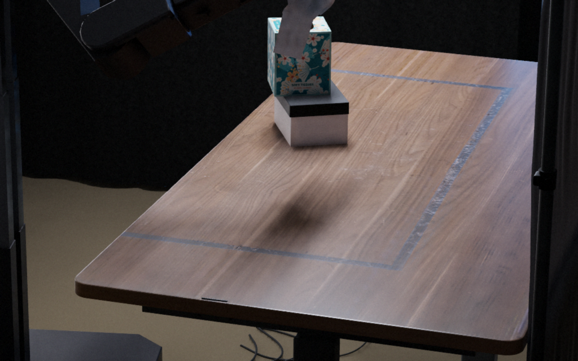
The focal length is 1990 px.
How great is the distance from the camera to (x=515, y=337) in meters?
3.035

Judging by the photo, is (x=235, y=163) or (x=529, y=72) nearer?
(x=235, y=163)

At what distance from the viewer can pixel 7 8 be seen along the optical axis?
399.4 centimetres

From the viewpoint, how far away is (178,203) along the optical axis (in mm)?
3559

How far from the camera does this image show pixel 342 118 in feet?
12.650

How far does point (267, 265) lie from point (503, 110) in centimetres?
96.7

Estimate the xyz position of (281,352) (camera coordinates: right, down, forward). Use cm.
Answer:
(-1.9, 43.2, 500.4)

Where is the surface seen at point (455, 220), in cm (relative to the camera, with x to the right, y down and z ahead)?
(29.2, 7.1, 349.4)

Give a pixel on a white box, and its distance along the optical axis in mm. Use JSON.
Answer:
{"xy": [312, 130], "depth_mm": 3851}

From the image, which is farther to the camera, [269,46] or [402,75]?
[402,75]

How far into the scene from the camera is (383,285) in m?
3.218

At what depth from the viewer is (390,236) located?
3.420 metres

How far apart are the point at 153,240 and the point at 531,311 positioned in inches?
27.37

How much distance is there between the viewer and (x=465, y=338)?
3.041m

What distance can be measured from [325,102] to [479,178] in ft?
1.144

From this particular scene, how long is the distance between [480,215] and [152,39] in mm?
656

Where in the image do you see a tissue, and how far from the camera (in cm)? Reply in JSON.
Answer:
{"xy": [302, 12], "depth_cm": 365.0}

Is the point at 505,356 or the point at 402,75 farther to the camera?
the point at 505,356

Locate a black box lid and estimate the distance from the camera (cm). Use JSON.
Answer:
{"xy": [341, 104], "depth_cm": 384.4}

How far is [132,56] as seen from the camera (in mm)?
3472
